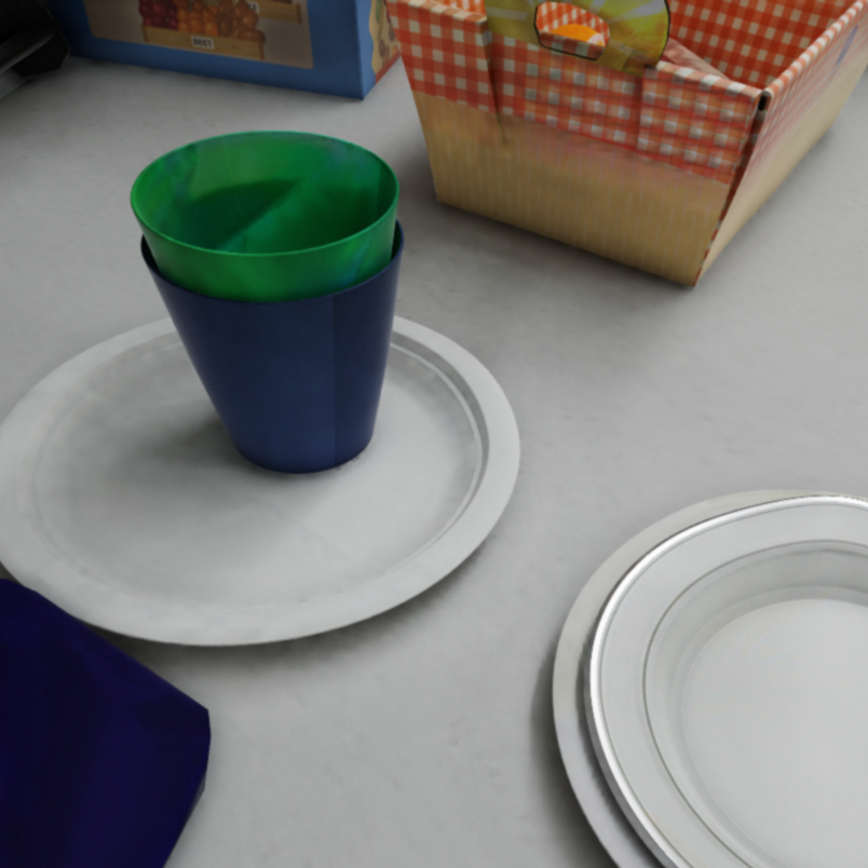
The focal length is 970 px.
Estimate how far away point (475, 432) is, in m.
0.36
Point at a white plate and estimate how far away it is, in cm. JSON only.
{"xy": [810, 753], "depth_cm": 27.7}
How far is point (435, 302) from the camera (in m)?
0.43
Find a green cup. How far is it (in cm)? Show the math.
Location: (202, 209)
Edges: (136, 215), (395, 215)
Apparent span = 395 − 136 = 259 px
True span ≈ 7.9 cm
Depth = focal length × true span ÷ apparent span = 970 × 7.9 ÷ 259 = 29.6 cm
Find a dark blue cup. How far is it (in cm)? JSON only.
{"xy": [283, 356], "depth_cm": 29.8}
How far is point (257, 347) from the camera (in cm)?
29.4
